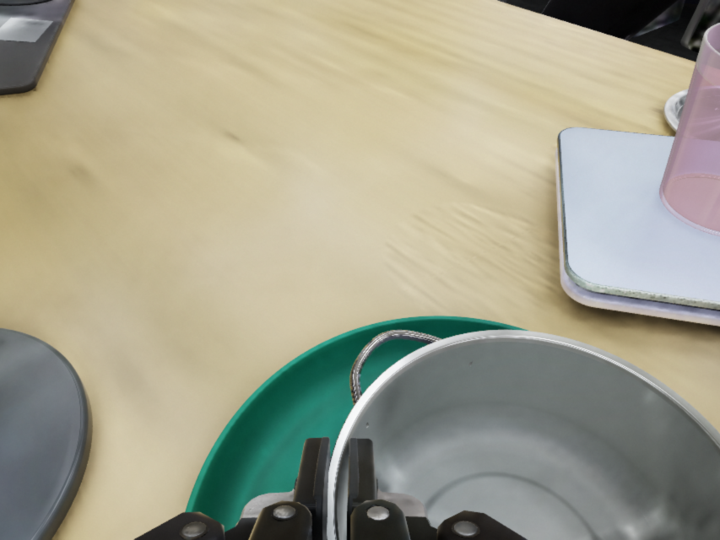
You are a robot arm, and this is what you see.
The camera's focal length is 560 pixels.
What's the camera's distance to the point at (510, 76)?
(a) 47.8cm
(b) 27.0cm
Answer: (a) 47.8cm
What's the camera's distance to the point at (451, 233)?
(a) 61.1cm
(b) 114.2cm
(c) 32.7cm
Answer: (c) 32.7cm
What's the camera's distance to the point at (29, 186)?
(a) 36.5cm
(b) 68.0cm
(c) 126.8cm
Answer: (a) 36.5cm
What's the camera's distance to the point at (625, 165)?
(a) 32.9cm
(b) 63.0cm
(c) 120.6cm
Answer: (a) 32.9cm
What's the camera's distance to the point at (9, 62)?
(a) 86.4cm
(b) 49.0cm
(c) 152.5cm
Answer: (b) 49.0cm
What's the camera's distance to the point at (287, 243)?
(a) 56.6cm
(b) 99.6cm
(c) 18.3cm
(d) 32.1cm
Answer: (d) 32.1cm
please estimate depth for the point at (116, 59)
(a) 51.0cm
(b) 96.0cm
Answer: (a) 51.0cm
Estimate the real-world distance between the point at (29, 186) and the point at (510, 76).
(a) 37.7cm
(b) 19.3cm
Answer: (a) 37.7cm
